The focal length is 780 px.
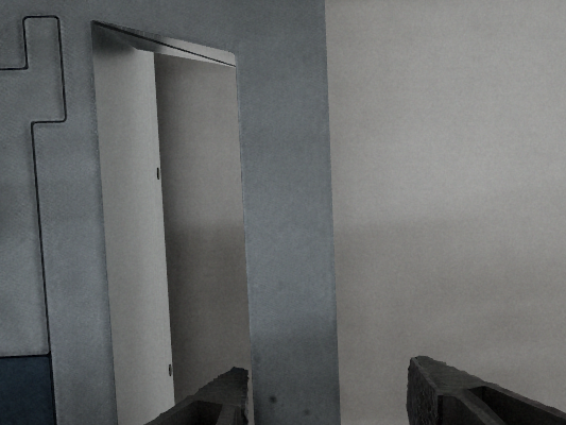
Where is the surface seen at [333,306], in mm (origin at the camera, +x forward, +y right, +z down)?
(129, 8, 15)

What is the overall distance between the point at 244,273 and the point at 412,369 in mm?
84

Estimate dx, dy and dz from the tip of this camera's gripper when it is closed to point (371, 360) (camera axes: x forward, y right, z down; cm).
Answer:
(8.0, 1.6, 0.5)

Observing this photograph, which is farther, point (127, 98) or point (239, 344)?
point (239, 344)

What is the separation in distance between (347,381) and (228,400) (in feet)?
0.334

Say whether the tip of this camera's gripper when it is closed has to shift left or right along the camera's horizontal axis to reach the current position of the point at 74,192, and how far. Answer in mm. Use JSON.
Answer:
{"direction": "left", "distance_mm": 42}

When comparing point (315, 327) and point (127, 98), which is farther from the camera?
point (127, 98)

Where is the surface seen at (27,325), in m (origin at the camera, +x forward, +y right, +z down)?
(0.128, -0.042, 0.018)

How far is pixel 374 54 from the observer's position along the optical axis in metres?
0.209

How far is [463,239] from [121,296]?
11.0 cm

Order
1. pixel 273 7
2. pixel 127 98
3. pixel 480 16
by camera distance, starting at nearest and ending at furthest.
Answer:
pixel 273 7
pixel 127 98
pixel 480 16

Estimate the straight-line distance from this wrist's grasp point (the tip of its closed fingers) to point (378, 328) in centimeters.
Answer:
8.1

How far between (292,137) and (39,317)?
50 mm

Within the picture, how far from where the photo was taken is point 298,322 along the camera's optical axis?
12.9cm

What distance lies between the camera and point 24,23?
122 mm

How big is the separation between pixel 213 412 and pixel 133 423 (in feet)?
0.096

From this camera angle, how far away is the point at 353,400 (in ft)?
0.723

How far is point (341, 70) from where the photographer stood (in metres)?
0.210

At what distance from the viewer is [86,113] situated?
124mm

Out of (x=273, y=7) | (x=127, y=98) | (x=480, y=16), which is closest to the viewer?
(x=273, y=7)

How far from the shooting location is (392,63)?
21.0 cm

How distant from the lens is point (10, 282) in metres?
0.127

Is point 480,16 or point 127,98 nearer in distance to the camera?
point 127,98

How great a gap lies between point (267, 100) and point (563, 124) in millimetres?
119

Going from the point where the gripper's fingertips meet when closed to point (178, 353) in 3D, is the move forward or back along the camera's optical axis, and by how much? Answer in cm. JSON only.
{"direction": "forward", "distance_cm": 7.8}

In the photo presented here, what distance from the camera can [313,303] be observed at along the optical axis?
128 millimetres

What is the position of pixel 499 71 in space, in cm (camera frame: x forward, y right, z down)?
(21.1, 5.9, -3.8)
